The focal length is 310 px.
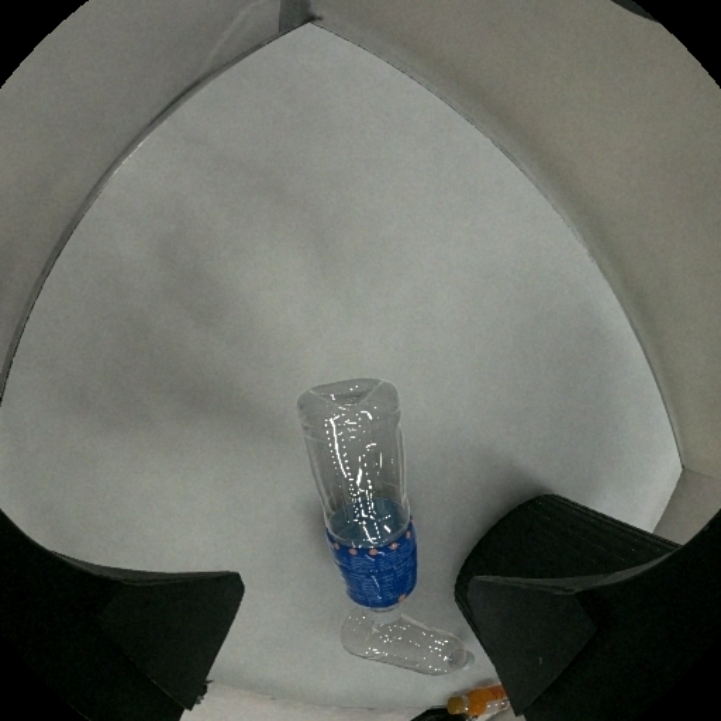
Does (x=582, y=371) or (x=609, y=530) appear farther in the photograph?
(x=582, y=371)

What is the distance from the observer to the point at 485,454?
0.850ft

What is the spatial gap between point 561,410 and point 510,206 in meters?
0.215

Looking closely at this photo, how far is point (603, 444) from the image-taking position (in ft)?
1.019

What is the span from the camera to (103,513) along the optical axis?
18.1 centimetres

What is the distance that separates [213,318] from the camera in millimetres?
198

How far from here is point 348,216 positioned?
0.215 meters

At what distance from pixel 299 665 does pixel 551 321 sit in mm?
477

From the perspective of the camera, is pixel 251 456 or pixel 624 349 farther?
pixel 624 349

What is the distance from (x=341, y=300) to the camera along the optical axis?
0.219 m

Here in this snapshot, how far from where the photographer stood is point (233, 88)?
0.180 metres

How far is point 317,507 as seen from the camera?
0.741 feet

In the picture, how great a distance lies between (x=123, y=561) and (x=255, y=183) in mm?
349

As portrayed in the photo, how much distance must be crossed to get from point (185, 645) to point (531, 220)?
1.213 ft

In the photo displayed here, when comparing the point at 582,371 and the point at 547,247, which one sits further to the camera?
the point at 582,371

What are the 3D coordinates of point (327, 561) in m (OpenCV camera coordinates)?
(-0.029, 0.175, 0.232)

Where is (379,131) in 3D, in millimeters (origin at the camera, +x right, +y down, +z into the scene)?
(16, -194, 214)
